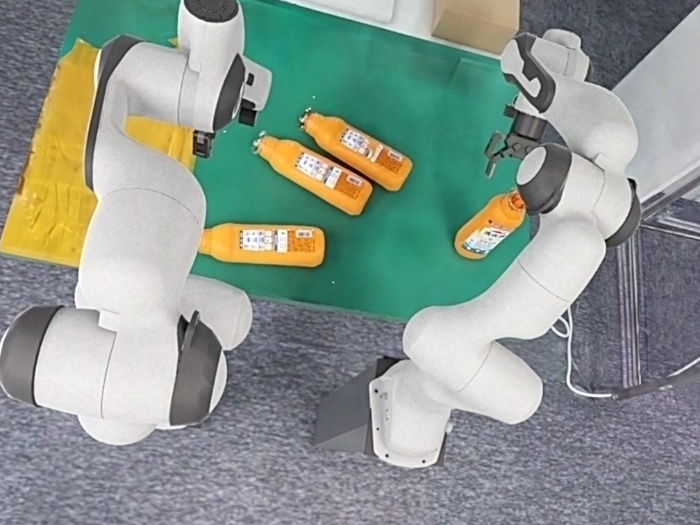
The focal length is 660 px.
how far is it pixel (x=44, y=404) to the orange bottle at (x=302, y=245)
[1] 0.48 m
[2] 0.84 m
2
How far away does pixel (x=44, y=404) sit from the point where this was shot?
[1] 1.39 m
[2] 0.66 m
2
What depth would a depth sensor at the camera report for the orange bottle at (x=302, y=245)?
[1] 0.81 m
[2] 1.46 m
2
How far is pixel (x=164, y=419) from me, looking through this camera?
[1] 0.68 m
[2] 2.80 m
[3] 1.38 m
1
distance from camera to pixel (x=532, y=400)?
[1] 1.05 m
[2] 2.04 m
1
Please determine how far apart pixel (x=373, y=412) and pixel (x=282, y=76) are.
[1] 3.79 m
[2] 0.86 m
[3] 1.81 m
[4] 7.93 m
2
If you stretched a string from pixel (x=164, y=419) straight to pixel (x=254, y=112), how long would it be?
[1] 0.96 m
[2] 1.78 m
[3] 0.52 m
3
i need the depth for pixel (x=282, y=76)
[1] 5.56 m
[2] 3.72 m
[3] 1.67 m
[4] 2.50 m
3
